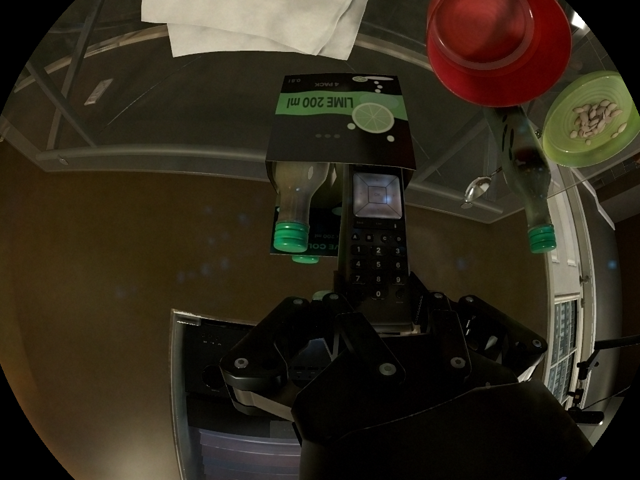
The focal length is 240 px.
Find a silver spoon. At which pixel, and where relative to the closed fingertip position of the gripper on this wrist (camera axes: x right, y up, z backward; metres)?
(476,185), offset (0.236, 0.125, -0.179)

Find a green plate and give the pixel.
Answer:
[559, 129]

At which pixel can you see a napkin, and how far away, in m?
(185,41), 0.133 m

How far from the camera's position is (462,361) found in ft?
0.202

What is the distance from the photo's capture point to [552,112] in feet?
0.447

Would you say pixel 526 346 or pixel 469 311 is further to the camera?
pixel 469 311

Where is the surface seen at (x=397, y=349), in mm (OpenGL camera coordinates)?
(30, -42, -81)

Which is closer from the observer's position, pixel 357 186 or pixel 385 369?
pixel 385 369

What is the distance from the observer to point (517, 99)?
124 millimetres

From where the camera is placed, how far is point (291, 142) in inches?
6.41

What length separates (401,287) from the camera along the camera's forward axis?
14.3 centimetres

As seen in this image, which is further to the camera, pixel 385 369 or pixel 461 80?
pixel 461 80

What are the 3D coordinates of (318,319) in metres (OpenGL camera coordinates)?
(-0.001, -0.039, -0.112)

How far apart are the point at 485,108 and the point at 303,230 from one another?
22.4 centimetres

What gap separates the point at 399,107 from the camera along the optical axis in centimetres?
16.8

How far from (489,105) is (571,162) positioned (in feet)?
0.778

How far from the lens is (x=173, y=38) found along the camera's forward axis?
0.126 m

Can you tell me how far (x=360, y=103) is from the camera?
171mm

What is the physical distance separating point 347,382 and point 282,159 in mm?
142

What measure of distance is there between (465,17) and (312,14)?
121 mm

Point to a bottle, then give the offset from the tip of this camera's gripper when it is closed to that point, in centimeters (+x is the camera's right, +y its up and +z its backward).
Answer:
[525, 182], offset (13.3, 7.8, 2.4)
